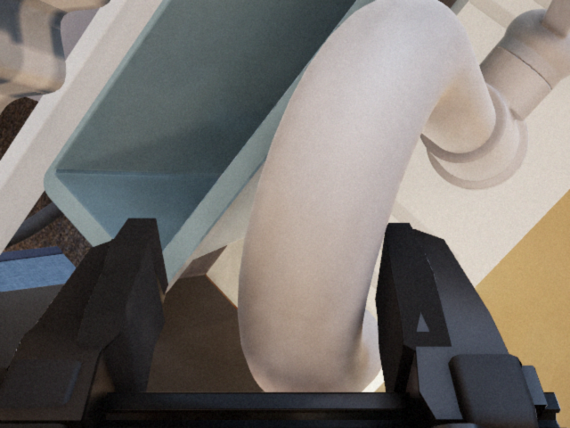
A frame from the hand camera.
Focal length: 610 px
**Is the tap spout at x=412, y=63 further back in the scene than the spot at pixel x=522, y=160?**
no

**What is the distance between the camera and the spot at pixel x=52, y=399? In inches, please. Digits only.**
3.7

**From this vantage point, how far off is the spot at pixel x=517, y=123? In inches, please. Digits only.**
11.8

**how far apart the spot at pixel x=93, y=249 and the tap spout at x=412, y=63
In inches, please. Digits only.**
2.9

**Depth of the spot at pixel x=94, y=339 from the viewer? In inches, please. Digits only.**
4.1

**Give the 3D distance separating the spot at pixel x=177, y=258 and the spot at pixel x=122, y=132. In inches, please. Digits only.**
2.2

